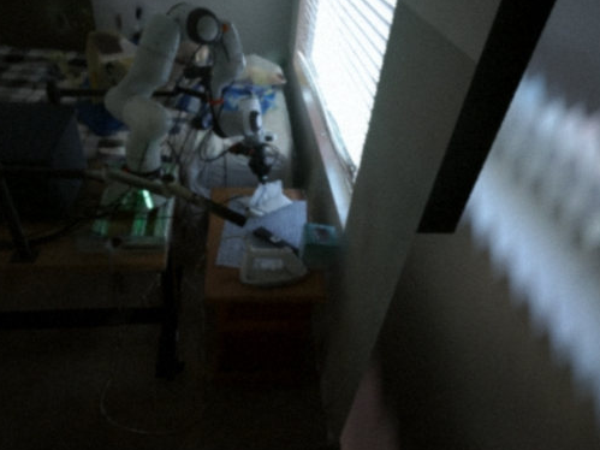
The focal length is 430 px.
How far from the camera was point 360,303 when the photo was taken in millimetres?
1387

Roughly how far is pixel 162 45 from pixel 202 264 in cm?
135.2

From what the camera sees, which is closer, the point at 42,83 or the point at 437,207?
the point at 437,207

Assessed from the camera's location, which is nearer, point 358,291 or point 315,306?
point 358,291

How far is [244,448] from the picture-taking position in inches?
65.53

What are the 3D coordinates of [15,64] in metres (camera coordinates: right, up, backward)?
(-1.738, 0.979, -2.648)

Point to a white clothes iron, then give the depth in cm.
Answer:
[278, 274], 149.0 cm

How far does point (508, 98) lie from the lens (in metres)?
1.33

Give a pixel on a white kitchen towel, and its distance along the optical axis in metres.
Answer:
(262,200), 1.862 metres

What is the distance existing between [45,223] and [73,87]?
4.287 feet

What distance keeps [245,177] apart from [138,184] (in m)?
1.08

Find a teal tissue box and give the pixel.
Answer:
(318,259)

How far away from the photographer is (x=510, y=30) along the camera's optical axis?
1.20 meters

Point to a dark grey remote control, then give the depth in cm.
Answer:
[259, 232], 168.0 cm

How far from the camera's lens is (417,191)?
97.3 cm

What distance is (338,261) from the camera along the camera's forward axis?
1.67 metres

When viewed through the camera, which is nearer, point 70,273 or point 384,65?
point 384,65

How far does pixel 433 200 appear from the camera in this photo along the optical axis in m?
1.56

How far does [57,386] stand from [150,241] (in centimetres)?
86.6

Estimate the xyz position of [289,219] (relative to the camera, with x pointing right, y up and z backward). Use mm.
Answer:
(-45, 22, -1806)

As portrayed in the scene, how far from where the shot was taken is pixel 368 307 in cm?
130.2
